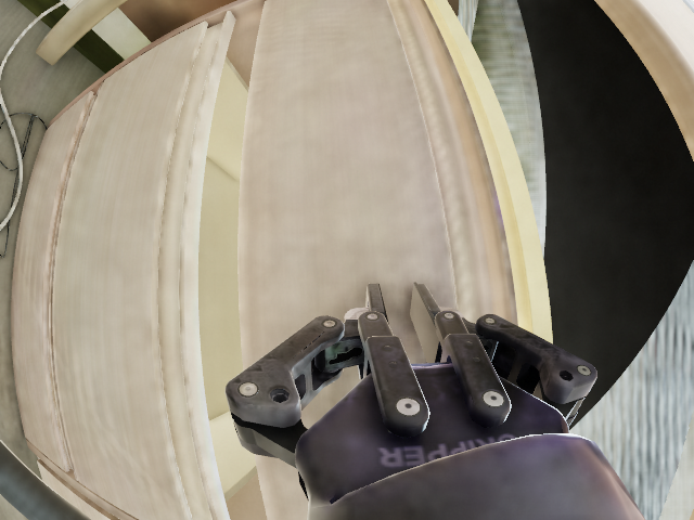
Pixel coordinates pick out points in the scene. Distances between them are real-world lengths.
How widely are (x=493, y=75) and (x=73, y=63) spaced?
890 millimetres

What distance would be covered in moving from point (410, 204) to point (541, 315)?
0.366 ft

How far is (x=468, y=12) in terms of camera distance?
35.4cm

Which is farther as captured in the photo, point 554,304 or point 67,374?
point 554,304

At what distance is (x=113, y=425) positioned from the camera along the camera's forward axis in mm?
199

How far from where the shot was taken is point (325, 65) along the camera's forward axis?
0.744ft

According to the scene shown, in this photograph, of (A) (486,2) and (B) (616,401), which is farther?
(A) (486,2)

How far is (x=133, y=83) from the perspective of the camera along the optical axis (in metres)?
0.283

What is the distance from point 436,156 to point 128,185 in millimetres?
290

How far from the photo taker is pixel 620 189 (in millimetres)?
182

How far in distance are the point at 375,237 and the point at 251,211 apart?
3.73 inches

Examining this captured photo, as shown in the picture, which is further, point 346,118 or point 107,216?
point 107,216

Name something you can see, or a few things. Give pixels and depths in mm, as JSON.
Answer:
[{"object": "drawer", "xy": [62, 139], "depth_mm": 314}]

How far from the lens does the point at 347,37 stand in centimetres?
23.0

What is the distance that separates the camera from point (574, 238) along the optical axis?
0.912ft

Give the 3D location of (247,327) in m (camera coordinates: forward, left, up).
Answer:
(0.197, 0.069, -0.047)

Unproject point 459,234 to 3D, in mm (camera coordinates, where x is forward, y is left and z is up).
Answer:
(195, -77, 17)

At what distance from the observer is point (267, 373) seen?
3.42 inches
